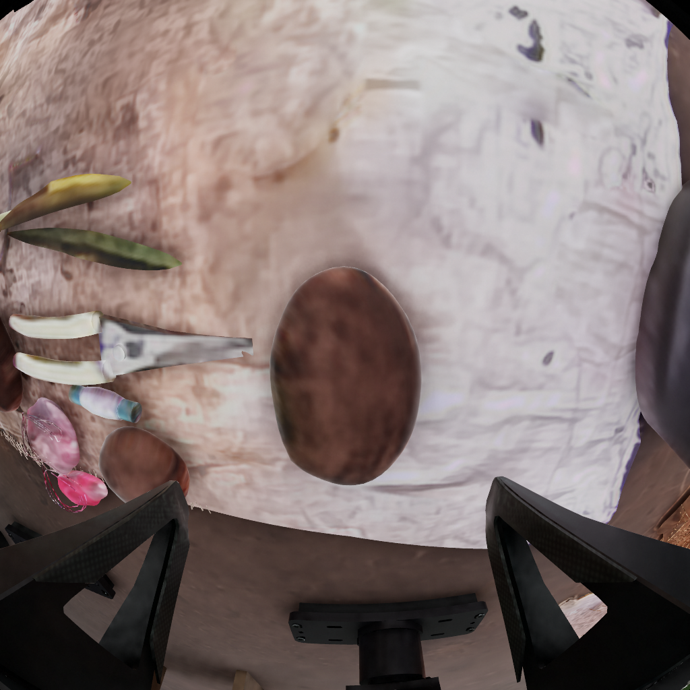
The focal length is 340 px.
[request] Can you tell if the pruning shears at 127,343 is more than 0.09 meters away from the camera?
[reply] Yes.
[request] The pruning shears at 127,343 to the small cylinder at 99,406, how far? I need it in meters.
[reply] It's about 0.047 meters.
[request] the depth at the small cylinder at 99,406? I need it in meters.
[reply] About 0.169 meters from the camera.
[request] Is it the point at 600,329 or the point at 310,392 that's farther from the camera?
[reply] The farther one is the point at 600,329.
